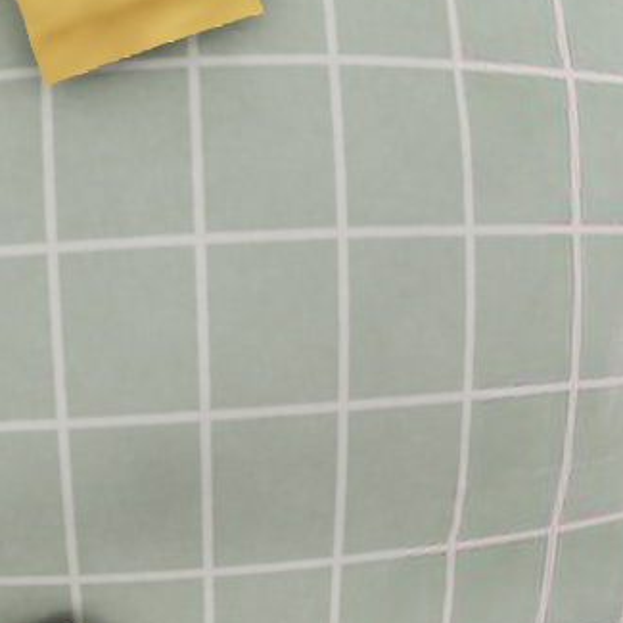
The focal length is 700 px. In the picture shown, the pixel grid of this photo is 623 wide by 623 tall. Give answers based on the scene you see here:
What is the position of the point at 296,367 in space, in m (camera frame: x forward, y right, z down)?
(0.191, -0.004, 0.015)

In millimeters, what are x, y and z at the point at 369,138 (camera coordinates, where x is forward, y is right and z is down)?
(189, 17, -47)

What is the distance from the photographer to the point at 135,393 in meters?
0.18

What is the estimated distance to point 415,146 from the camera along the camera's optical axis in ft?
0.63

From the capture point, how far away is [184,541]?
0.621 ft

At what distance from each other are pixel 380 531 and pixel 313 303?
7.1cm

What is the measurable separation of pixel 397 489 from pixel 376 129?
0.336ft

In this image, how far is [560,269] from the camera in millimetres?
208

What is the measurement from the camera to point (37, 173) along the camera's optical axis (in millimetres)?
169

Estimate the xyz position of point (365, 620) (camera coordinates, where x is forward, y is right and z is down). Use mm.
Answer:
(206, 20, 95)

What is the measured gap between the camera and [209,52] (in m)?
0.18

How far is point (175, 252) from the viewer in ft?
0.59

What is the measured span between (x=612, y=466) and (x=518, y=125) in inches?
4.49

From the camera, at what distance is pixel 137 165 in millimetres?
175

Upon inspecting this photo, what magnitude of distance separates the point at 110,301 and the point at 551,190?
0.436 feet

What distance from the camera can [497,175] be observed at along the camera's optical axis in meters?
0.20
